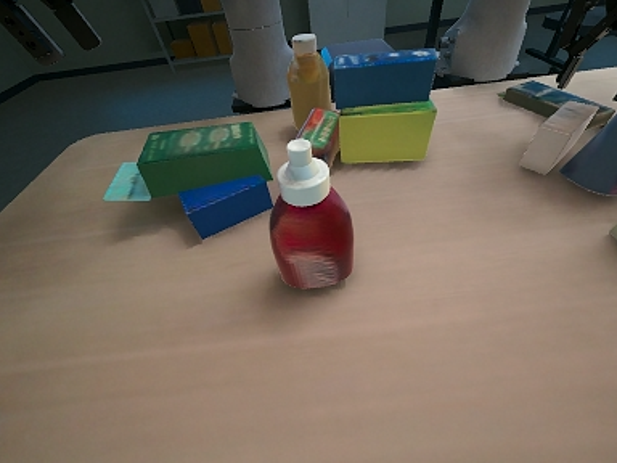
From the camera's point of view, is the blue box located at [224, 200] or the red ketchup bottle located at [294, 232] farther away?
blue box

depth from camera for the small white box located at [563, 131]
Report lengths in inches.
12.7

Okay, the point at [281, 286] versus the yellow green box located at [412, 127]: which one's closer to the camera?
point at [281, 286]

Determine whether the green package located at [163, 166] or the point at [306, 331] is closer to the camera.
point at [306, 331]

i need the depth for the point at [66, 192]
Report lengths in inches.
18.7

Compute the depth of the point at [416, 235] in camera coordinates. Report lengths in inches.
12.5

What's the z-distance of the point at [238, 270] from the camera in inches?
12.5

